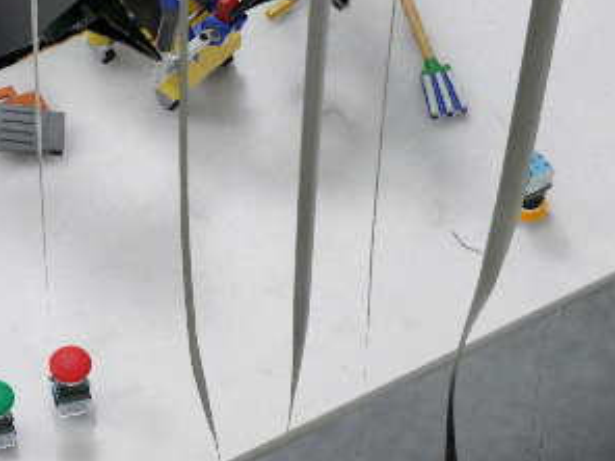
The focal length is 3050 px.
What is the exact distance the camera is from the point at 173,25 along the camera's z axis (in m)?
2.936

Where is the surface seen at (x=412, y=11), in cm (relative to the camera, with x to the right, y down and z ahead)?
(11.2, -23.4, 324.7)

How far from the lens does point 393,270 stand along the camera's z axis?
3087mm

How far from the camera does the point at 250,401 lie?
299.4 centimetres

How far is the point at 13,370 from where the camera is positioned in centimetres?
300.3

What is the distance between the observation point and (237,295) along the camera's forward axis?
3063mm

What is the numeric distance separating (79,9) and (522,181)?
1.630 feet

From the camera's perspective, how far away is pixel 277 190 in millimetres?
3137

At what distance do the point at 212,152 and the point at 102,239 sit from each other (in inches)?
6.17

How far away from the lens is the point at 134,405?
2986mm

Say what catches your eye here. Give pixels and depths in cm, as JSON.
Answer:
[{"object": "mop", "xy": [439, 94], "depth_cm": 319.2}, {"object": "plate", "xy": [3, 133], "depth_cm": 313.3}, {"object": "red button", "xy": [67, 397], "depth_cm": 294.8}]

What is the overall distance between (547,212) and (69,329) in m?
0.508

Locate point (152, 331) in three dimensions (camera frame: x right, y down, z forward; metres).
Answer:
(-0.154, 0.100, 3.035)

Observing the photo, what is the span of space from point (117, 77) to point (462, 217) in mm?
397

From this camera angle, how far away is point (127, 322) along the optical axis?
9.972 ft
